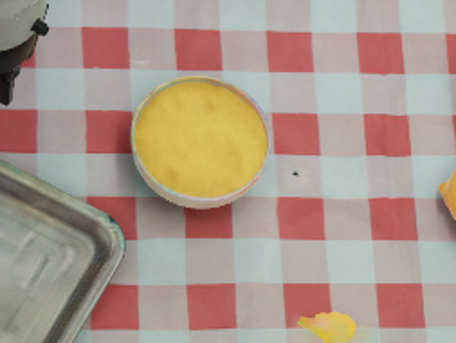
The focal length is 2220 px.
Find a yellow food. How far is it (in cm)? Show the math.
Position in the image: (182, 134)
Edges: (135, 139), (266, 139)
Size in the image = 266 - 135 = 131 px
Real size ≈ 10.9 cm
Distance = focal length · real size / size in the image = 2220 · 10.9 / 131 = 184.7 cm
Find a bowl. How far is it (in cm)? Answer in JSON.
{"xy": [188, 201], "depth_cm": 181.1}
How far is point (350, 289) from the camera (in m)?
1.859
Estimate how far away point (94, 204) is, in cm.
184.9
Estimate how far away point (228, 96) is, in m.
1.858
